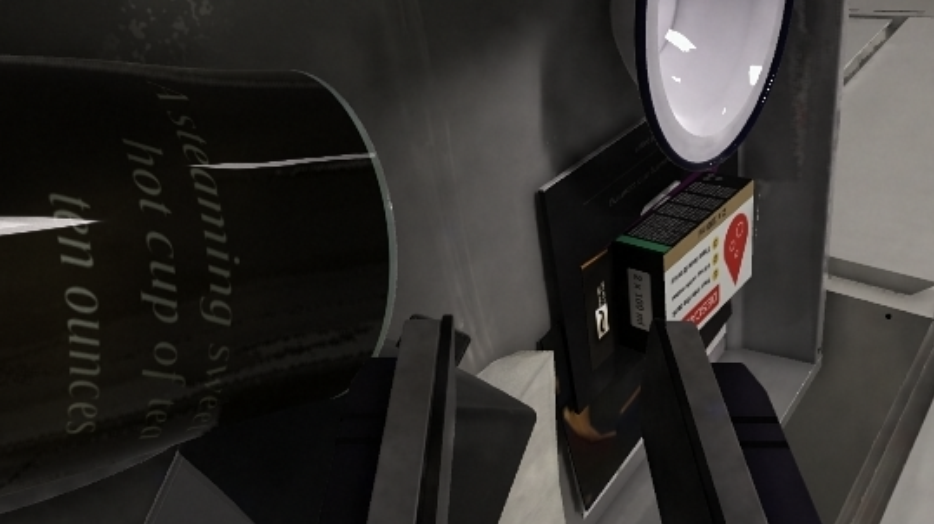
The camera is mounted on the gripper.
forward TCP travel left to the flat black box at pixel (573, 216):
22.2 centimeters
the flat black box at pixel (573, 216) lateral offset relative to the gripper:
3.2 centimeters to the right
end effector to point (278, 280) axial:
3.3 centimeters
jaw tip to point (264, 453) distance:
12.9 centimeters
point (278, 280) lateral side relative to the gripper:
left
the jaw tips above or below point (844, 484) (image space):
above
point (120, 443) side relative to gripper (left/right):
left
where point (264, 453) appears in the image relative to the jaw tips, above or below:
below
